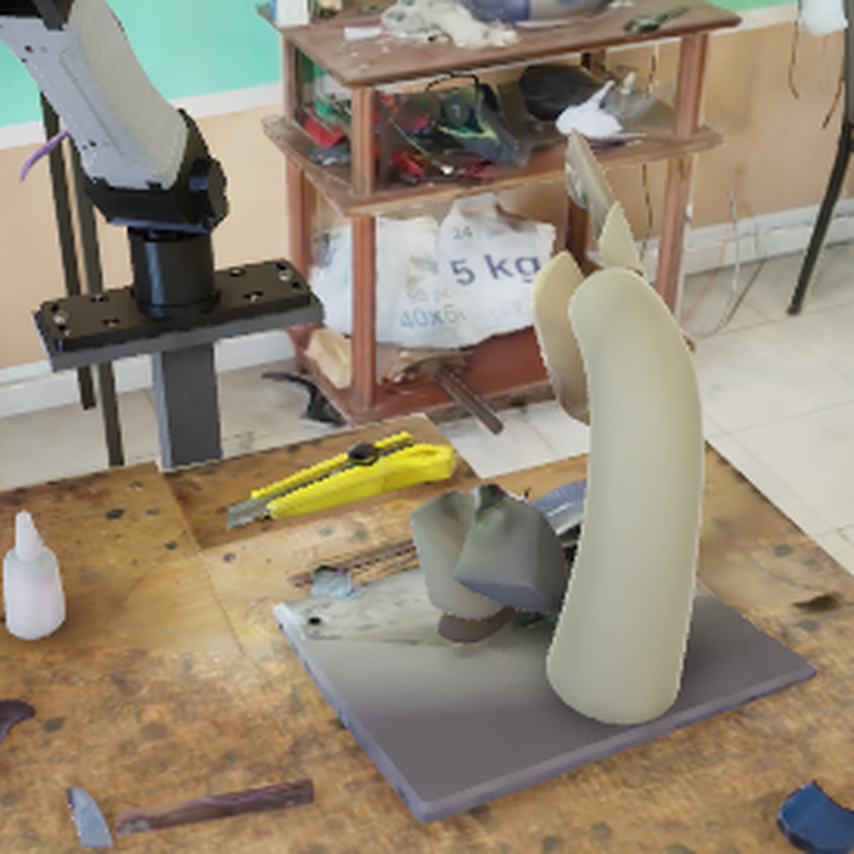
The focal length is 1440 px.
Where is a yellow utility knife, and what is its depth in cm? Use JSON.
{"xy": [290, 495], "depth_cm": 87.2}
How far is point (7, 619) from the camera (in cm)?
76.9
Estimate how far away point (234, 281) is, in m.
1.108
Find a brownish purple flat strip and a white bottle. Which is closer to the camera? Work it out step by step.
Brownish purple flat strip: at (249, 802), depth ≈ 65.7 cm
White bottle: at (23, 588), depth ≈ 75.1 cm
Compare the depths: 65.7 < 75.1
Closer to the camera: brownish purple flat strip
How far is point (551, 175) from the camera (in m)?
2.246
